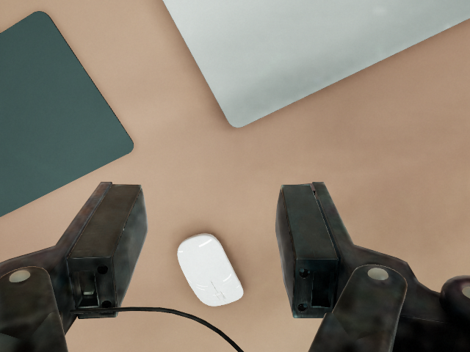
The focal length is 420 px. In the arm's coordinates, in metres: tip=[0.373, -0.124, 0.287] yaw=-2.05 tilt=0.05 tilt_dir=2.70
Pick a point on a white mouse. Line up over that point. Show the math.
White mouse: at (199, 251)
Where the gripper would land: (226, 57)
Gap right in the picture: about -0.034 m
Gap up in the picture: about -0.226 m
Picture right, in the arm's axes = (cos(yaw), sin(yaw)) = (cos(-2.05), sin(-2.05)) = (-0.461, -0.887)
Picture up, in the arm's axes = (-sin(yaw), cos(yaw)) = (0.887, -0.461)
Move = gap right * picture right + gap up * picture up = -0.034 * (-0.461, -0.887) + (-0.226) * (0.887, -0.461) = (-0.185, 0.134) m
New position = tip + move = (0.373, -0.124) + (-0.185, 0.134) = (0.188, 0.010) m
Distance to move = sqrt((-0.185)^2 + 0.134^2) = 0.228 m
Lined up already (within 0.02 m)? 0.228 >= 0.02, so no
